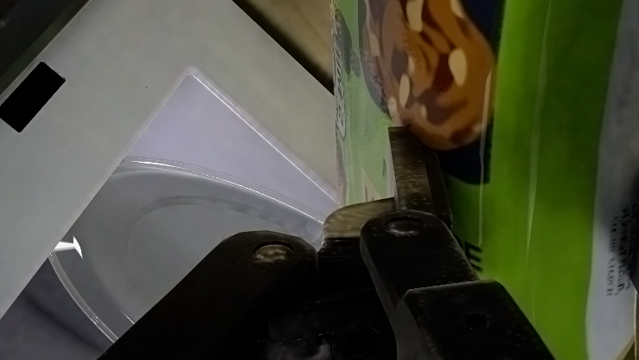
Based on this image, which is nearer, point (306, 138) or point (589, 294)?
point (589, 294)

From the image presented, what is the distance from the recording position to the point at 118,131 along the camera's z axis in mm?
292

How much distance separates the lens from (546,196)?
0.465 ft

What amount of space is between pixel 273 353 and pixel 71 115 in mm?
182

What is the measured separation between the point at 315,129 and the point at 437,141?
0.189 meters

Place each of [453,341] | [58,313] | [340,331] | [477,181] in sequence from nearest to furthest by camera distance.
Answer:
[453,341] < [340,331] < [477,181] < [58,313]

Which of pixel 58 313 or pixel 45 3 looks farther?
pixel 58 313

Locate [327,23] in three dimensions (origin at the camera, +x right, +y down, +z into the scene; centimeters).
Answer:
(0.3, -5.8, 34.2)

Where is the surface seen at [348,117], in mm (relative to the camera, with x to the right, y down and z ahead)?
(7, -14, 210)

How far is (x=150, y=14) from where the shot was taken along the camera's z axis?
1.025 ft

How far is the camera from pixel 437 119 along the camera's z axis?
0.490 feet

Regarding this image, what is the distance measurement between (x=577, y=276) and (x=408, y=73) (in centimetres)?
4.4

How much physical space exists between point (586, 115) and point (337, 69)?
3.69 inches

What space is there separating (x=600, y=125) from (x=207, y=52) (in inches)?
8.03

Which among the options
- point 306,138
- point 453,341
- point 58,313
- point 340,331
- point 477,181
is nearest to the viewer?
point 453,341

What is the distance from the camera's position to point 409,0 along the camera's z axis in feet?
0.499

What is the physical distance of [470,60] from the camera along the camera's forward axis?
0.450ft

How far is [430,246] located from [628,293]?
0.181 feet

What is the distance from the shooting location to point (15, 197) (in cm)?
26.7

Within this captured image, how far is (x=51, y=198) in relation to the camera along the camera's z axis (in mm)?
273

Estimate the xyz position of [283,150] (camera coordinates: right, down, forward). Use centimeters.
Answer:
(-1.3, -1.1, 32.8)

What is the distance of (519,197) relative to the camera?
14.2 cm

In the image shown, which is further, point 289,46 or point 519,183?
point 289,46
